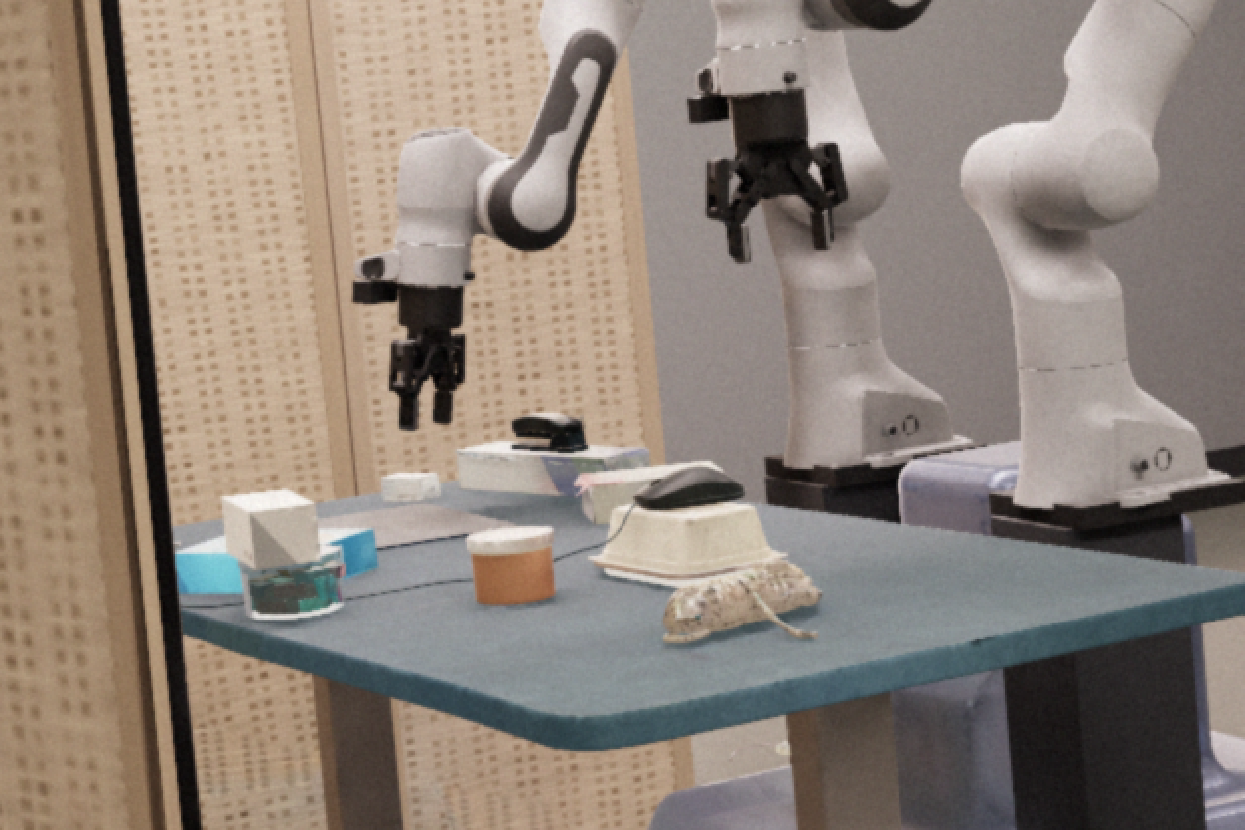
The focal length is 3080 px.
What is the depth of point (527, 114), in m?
4.314
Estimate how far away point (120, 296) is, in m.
2.004
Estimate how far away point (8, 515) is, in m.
2.133
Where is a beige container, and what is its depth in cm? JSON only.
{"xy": [725, 535], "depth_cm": 295.7}
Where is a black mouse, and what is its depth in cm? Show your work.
Pixel: (664, 493)
Opposite edges: (633, 494), (734, 480)
Size in pixels = √((734 - 633)² + (494 - 480)²) = 102 px
Actual size ≈ 10.0 cm
Distance from the camera = focal length × actual size / size in pixels = 3080 × 10.0 / 102 = 302.0 cm
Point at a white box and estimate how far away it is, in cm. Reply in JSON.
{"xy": [278, 517], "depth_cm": 293.6}
